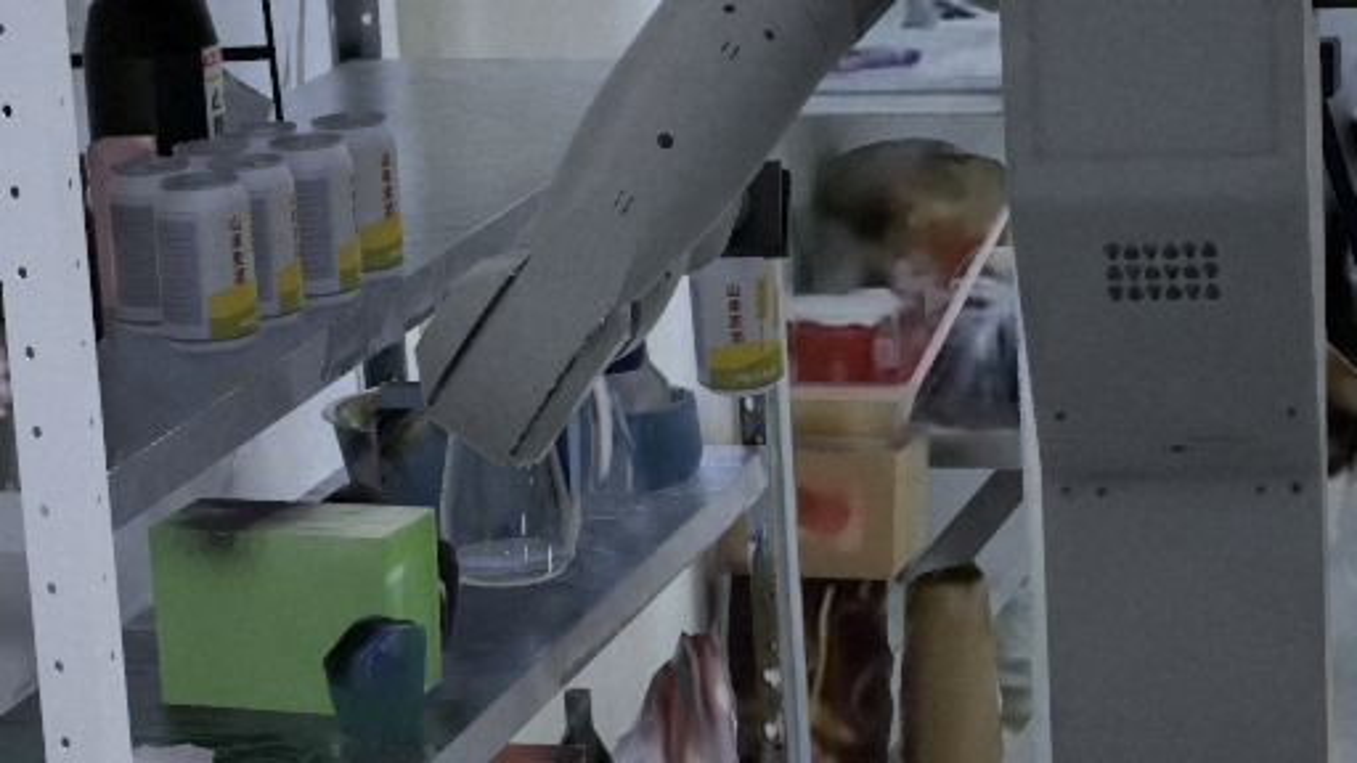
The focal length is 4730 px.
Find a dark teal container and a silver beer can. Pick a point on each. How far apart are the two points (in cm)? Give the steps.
Dark teal container: at (388, 684), depth ≈ 354.6 cm
Silver beer can: at (205, 268), depth ≈ 322.6 cm
Gap in the image plane ≈ 32.2 cm
Depth gap = 354.6 - 322.6 = 32.0 cm
Distance = √(gap in the image plane² + depth gap²) = √(32.2² + 32.0²) = 45.4 cm
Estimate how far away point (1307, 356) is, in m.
3.011
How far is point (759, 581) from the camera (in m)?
4.422
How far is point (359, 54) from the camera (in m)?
4.403
